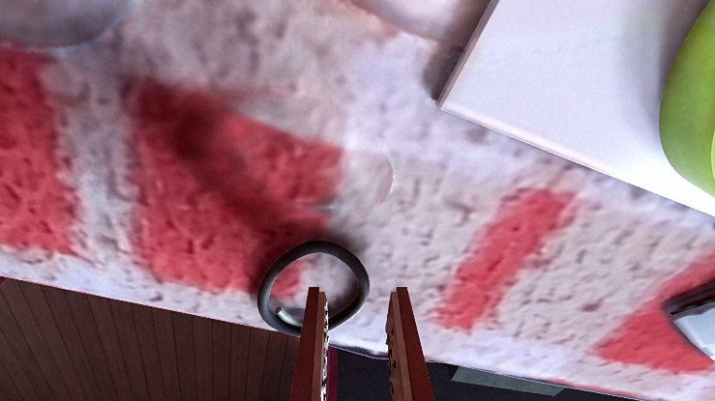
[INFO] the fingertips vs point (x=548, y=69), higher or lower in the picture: Lower
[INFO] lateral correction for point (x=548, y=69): Right
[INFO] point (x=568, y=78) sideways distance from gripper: 5.1 cm right
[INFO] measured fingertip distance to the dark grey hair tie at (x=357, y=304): 1.2 cm
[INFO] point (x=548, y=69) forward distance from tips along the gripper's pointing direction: 1.4 cm
